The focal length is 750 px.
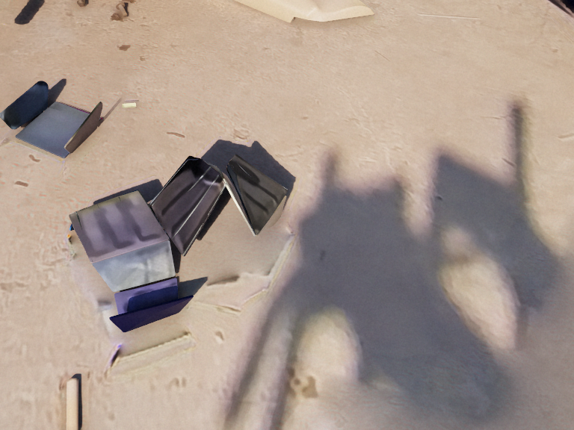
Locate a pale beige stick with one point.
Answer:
(72,412)

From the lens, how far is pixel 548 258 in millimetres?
724

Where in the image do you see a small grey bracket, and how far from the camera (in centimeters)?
[53,126], 80.7 centimeters

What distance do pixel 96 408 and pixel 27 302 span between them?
0.126 m

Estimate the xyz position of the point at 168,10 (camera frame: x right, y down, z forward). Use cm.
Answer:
(-15.5, -26.7, 97.7)

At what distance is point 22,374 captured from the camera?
0.612 metres

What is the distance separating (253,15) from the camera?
38.48 inches

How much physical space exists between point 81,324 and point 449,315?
0.325 metres

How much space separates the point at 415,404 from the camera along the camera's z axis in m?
0.611

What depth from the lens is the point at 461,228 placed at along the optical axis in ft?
2.446

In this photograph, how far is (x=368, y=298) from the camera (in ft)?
2.231

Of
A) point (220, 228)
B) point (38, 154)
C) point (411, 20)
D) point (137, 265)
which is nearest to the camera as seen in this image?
point (137, 265)

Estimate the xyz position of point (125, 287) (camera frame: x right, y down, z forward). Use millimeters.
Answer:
(-143, 65, 663)

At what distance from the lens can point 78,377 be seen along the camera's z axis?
0.613 m

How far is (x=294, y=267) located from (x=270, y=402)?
14.0 centimetres

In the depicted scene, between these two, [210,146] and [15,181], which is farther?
[210,146]

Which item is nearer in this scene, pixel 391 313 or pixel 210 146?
pixel 391 313

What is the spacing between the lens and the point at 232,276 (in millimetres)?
689

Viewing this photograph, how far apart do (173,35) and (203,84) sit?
10.7cm
